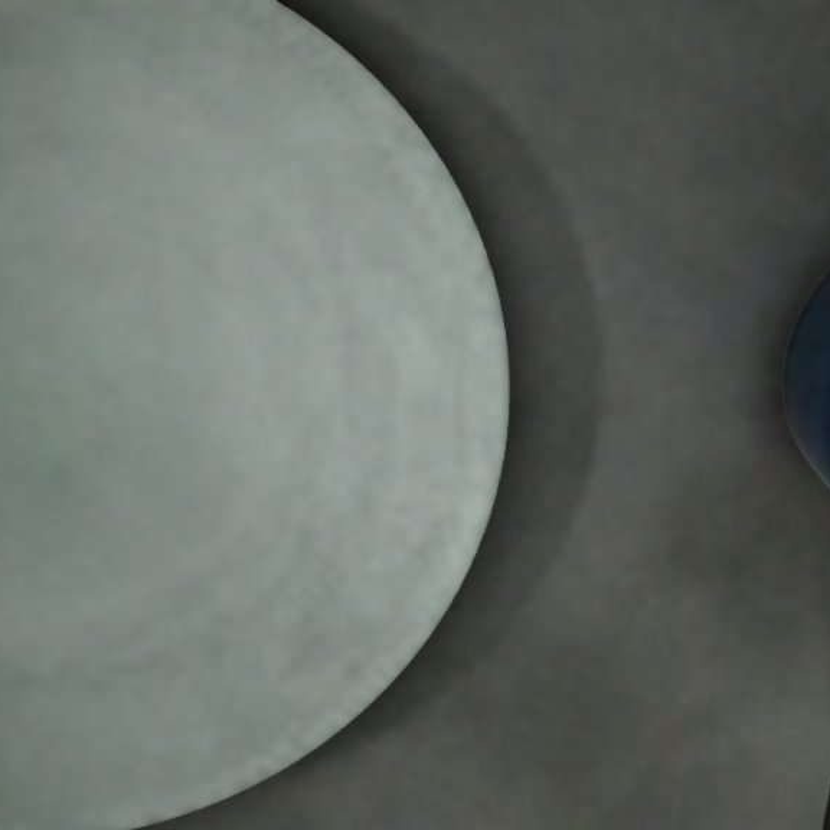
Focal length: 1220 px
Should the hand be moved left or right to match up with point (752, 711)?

right

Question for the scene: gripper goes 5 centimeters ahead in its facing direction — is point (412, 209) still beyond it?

yes

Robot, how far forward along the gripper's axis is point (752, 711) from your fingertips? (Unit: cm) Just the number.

10.0

